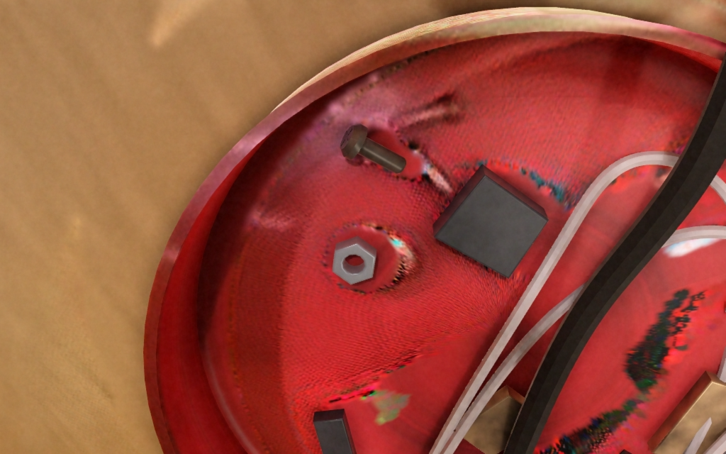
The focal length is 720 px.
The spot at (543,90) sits 10.3 centimeters from the camera.
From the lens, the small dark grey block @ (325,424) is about 12.8 centimeters away.
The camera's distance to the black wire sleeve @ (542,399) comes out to 11.5 centimeters.
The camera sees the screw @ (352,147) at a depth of 10.4 centimeters.
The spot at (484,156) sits 10.8 centimeters from the camera.
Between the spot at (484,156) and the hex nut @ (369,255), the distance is 2.3 centimeters.
